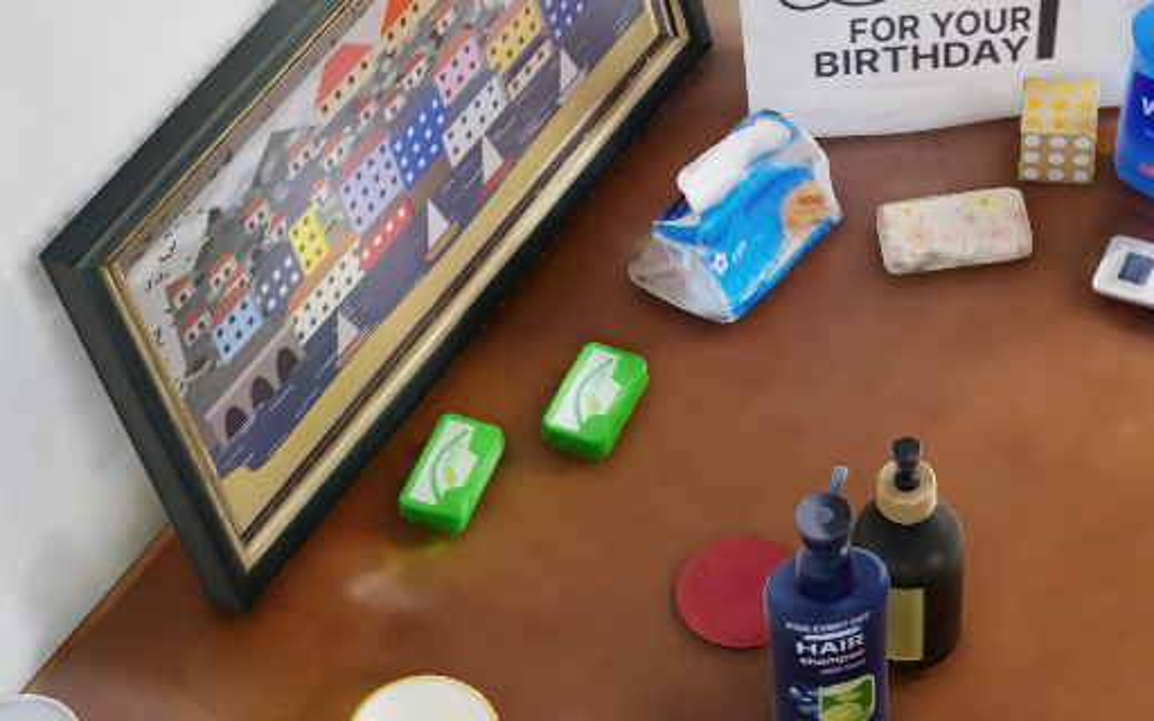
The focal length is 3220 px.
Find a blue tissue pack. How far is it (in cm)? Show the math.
Position in the image: (762, 228)
Edges: (660, 297), (815, 142)
Span in the image = sqrt((815 - 660)**2 + (297 - 142)**2) = 219 px
Real span ~ 16.0 cm
Distance = focal length * real span / span in the image = 3220 * 16.0 / 219 = 235.3 cm
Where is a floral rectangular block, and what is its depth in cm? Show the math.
Position in the image: (927, 228)
Edges: (879, 240), (1027, 221)
Span in the image = sqrt((1027 - 879)**2 + (240 - 221)**2) = 149 px
Real span ~ 10.9 cm
Distance = focal length * real span / span in the image = 3220 * 10.9 / 149 = 235.6 cm
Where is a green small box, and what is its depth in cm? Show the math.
Position in the image: (442, 508)
Edges: (419, 456), (483, 488)
Span in the image = sqrt((483 - 419)**2 + (488 - 456)**2) = 72 px
Real span ~ 5.1 cm
Distance = focal length * real span / span in the image = 3220 * 5.1 / 72 = 228.1 cm
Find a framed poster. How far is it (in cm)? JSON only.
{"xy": [185, 298], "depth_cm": 209.2}
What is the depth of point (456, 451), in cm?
227.3
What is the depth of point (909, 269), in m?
2.36
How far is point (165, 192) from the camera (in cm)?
202.8
